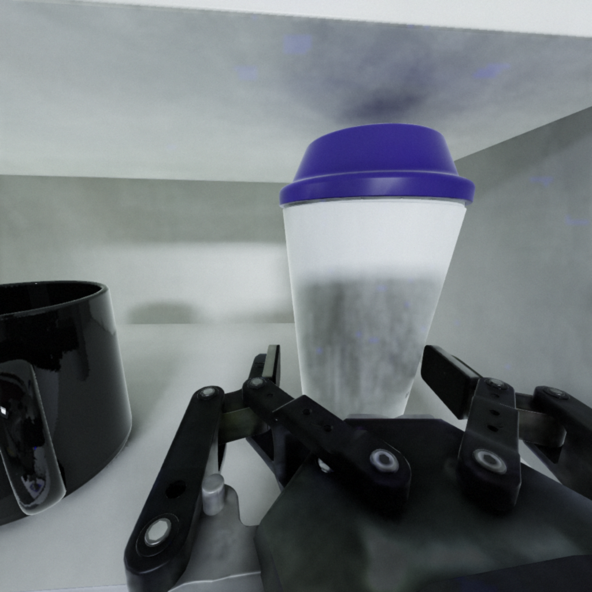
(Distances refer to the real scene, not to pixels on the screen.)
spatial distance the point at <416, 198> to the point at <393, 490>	0.090 m
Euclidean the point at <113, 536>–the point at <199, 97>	0.190 m
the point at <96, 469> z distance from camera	0.127 m
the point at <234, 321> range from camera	0.342 m
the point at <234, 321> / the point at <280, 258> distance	0.107 m
